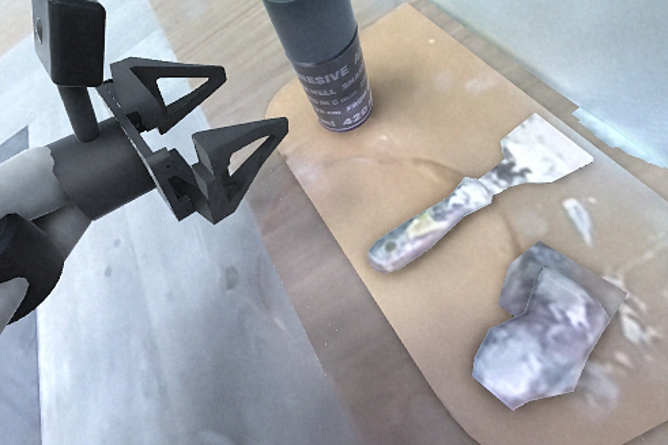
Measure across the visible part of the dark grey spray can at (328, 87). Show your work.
Physical size ≈ 5.9 cm
Edges: (307, 97), (365, 72)
Apparent size = √((365 - 307)² + (97 - 72)²) = 63 px
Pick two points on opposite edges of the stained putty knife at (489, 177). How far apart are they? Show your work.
Physical size ≈ 18.3 cm
Edges: (375, 241), (565, 136)
Apparent size = √((565 - 375)² + (241 - 136)²) = 217 px
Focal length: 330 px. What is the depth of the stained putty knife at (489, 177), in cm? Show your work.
Depth = focal length · physical size / apparent size = 330 · 18.3 / 217 = 27.8 cm
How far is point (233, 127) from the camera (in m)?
0.210
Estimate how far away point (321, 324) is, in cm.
28.8
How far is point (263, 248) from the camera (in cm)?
33.7
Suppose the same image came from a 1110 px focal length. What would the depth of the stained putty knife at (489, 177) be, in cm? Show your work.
Depth = focal length · physical size / apparent size = 1110 · 18.3 / 217 = 93.6 cm
